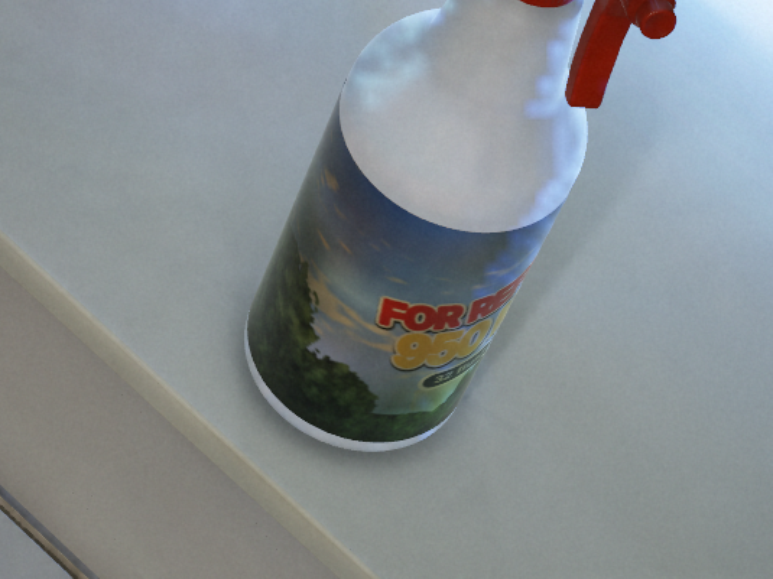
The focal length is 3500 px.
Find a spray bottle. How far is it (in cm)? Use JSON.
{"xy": [361, 264], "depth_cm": 119.8}
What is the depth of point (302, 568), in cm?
131.9
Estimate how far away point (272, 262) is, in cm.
126.2
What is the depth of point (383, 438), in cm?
127.2
